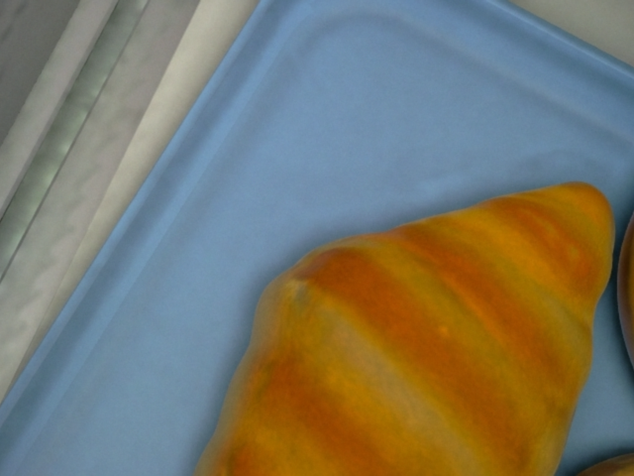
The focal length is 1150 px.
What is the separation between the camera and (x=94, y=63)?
347 mm

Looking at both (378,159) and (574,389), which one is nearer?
(574,389)

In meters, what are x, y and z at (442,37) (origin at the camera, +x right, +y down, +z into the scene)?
(0.036, -0.058, 0.330)

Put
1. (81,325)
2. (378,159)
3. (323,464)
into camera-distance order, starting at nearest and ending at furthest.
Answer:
(323,464)
(81,325)
(378,159)

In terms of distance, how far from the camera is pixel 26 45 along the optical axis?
1.318 ft

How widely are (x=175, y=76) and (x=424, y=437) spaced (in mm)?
134

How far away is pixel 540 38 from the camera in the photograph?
321 mm

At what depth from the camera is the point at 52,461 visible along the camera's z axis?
0.987 ft

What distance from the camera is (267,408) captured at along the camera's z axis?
0.267 metres

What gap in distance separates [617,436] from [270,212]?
0.363 feet

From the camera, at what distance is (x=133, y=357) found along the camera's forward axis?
0.308m

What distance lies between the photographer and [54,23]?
41.8cm

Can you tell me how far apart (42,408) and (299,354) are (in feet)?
0.254

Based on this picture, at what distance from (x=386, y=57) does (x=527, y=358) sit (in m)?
0.104

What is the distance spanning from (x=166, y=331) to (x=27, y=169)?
0.227 feet

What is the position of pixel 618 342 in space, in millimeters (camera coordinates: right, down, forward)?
(81, 28, 311)

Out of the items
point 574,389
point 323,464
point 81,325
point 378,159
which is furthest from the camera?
point 378,159

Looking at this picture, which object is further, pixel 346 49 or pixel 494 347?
pixel 346 49

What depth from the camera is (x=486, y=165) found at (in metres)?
0.322

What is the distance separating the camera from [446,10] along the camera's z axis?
32.8 centimetres

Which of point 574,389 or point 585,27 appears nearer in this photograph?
point 574,389

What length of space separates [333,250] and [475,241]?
3.4cm

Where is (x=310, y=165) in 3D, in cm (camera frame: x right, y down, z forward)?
(-0.2, -2.0, 32.1)
